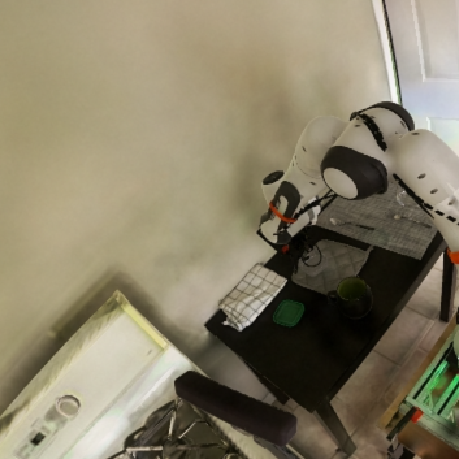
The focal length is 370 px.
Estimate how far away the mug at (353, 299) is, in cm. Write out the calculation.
Actual span ≈ 11.8 cm
Endpoints: (338, 284), (367, 313)
Span in the image = √((367 − 338)² + (313 − 284)²) = 41 px
Distance = focal length × actual span / span in the image = 370 × 11.8 / 41 = 106.5 cm
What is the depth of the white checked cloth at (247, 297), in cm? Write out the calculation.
Actual span ≈ 25.0 cm
Endpoints: (225, 324), (272, 270)
Span in the image = √((272 − 225)² + (324 − 270)²) = 72 px
Distance = focal length × actual span / span in the image = 370 × 25.0 / 72 = 128.5 cm
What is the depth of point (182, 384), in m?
0.441
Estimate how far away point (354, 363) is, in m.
1.050
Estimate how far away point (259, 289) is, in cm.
125.7
